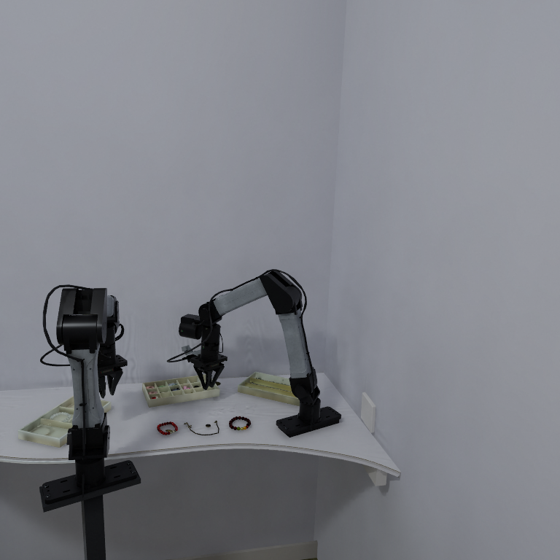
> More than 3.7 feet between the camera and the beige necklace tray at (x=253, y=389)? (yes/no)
yes
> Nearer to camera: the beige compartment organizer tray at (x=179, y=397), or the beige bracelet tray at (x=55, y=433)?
beige bracelet tray
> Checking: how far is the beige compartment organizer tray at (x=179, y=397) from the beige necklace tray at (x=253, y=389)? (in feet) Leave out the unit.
0.8
